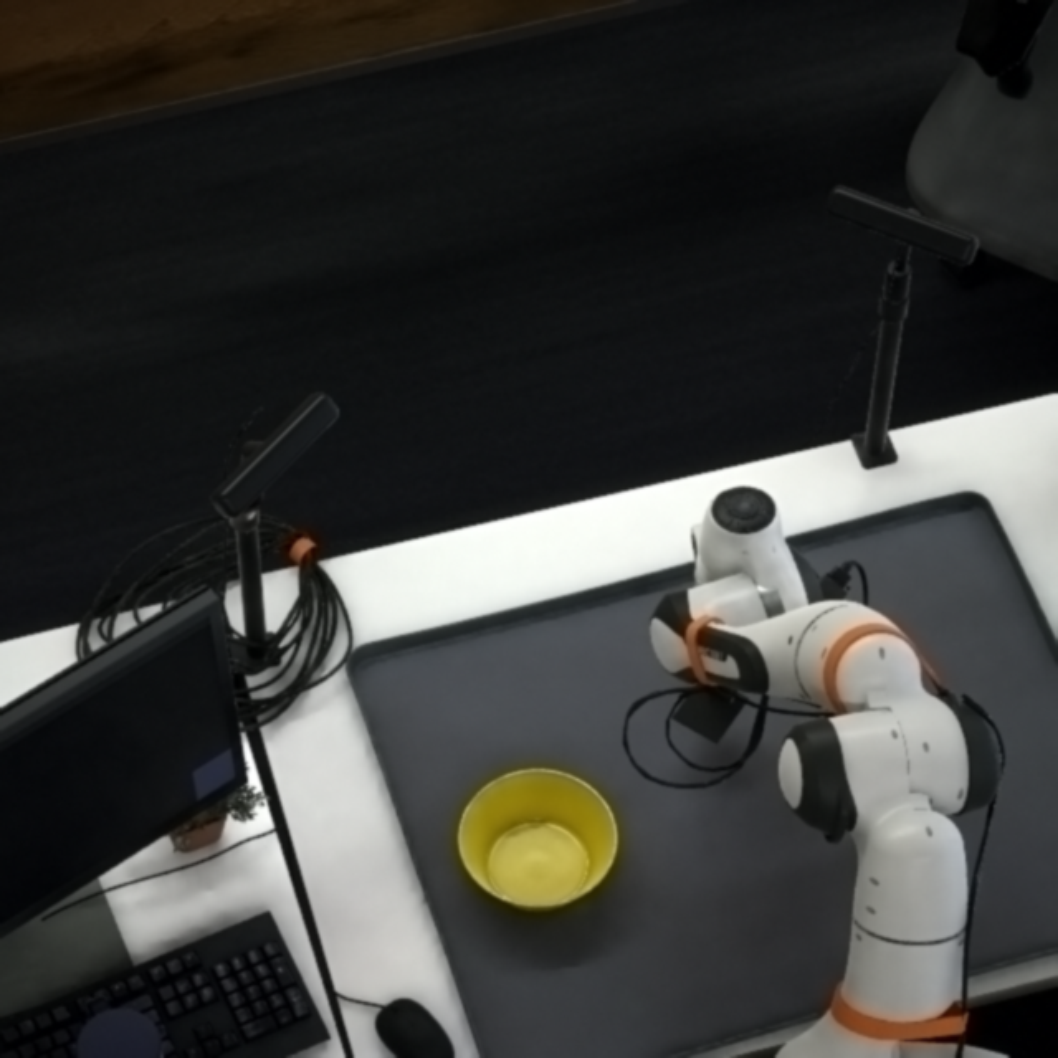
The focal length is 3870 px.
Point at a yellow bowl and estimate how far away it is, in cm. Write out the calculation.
Position in the image: (572, 847)
Edges: (468, 872), (606, 803)
Size in the image = √((606 - 468)² + (872 - 803)²) = 154 px
True size ≈ 17.5 cm
Depth = focal length × true size / size in the image = 3870 × 17.5 / 154 = 439.8 cm
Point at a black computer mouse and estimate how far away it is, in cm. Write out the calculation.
Position in the image: (405, 1034)
Edges: (375, 1028), (442, 1028)
Size in the image = 442 - 375 = 67 px
True size ≈ 7.5 cm
Depth = focal length × true size / size in the image = 3870 × 7.5 / 67 = 433.2 cm
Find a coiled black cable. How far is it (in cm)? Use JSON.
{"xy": [321, 579], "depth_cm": 459.6}
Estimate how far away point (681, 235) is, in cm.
585.3
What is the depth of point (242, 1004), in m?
4.243
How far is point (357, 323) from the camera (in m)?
5.756
